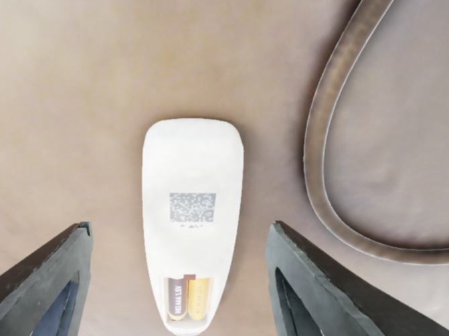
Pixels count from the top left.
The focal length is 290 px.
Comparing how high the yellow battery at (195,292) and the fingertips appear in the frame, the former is lower.
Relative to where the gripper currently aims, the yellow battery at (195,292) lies 0.6 cm right and 6.2 cm down.
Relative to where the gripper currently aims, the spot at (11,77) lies 5.6 cm left and 4.5 cm up.
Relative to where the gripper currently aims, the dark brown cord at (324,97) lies 4.9 cm right and 4.0 cm up.
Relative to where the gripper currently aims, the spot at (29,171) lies 6.2 cm left and 0.5 cm up.
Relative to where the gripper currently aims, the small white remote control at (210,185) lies 1.1 cm right and 1.1 cm up.
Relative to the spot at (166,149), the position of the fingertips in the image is lower.
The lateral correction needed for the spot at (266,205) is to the right.
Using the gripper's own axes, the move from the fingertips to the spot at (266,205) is 3.9 cm right, 1.7 cm down and 3.4 cm forward.
